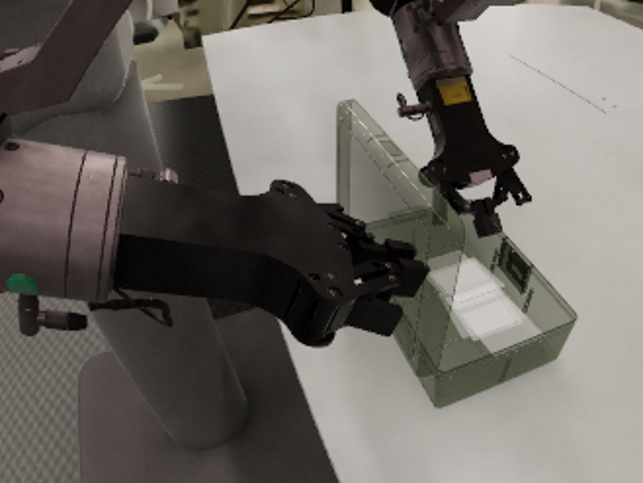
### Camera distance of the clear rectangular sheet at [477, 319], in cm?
35.6 cm

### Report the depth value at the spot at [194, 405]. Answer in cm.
73.4 cm

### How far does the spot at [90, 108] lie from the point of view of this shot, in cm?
43.3 cm

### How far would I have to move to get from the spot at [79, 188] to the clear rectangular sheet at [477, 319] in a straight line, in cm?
29.7 cm

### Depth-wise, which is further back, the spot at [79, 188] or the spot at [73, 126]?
the spot at [73, 126]

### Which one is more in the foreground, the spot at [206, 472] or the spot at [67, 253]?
the spot at [67, 253]

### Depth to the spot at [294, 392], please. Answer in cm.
90.2 cm

